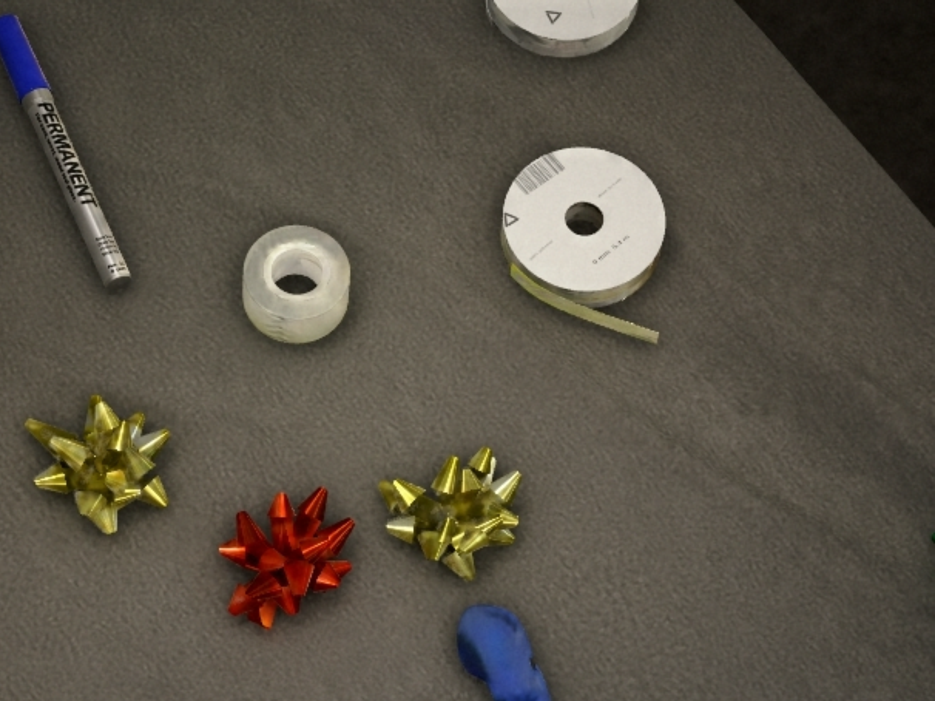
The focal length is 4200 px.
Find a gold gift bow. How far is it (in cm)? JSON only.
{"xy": [438, 535], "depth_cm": 204.5}
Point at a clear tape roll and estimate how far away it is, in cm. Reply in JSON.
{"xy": [323, 308], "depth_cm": 208.8}
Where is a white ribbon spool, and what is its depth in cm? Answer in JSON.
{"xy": [559, 192], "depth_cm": 212.7}
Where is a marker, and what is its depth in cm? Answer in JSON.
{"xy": [51, 139], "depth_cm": 213.9}
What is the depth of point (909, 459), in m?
2.093
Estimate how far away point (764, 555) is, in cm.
206.7
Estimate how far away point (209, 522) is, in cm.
206.5
